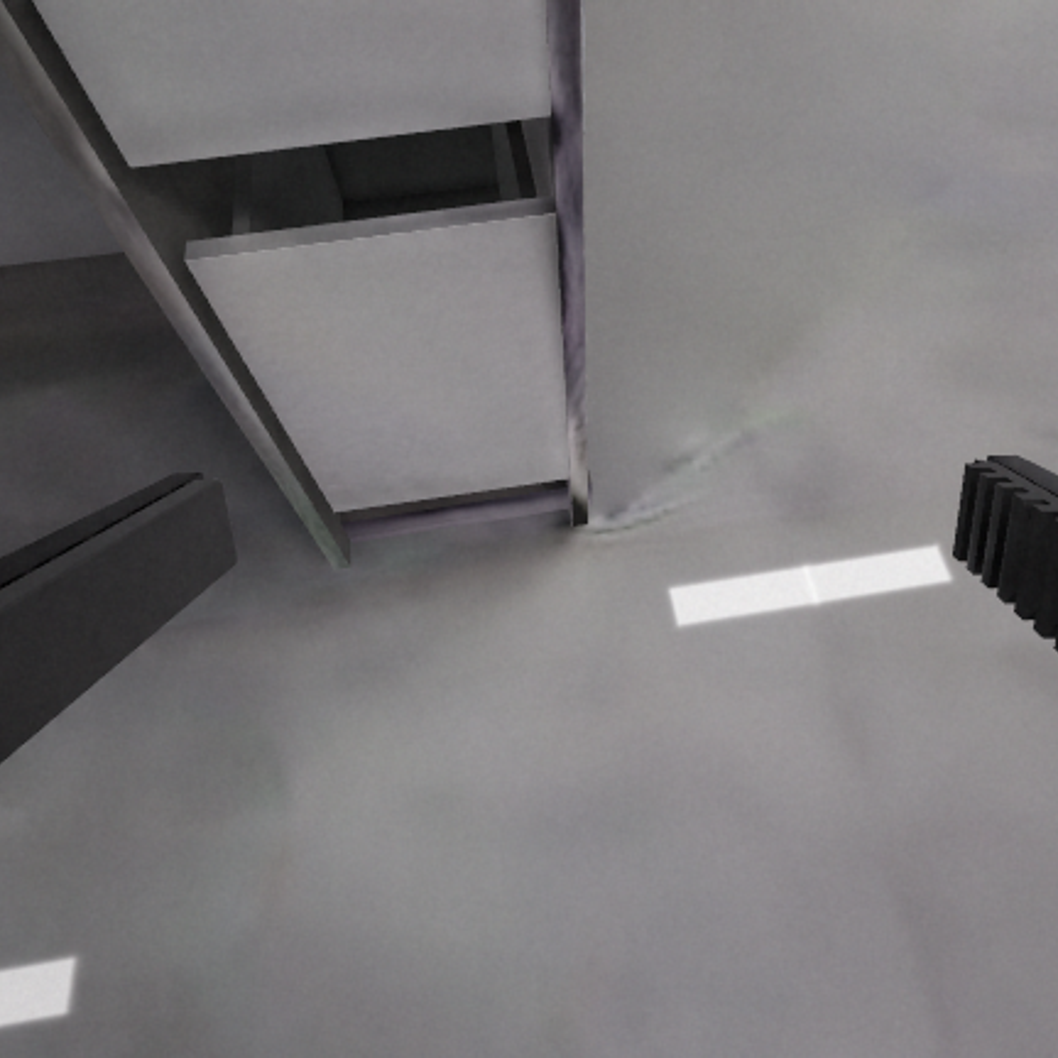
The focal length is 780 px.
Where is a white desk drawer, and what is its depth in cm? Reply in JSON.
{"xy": [427, 233], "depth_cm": 42.2}
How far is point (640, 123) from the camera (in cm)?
102.1
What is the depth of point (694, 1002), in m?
0.54
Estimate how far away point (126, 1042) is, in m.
0.53
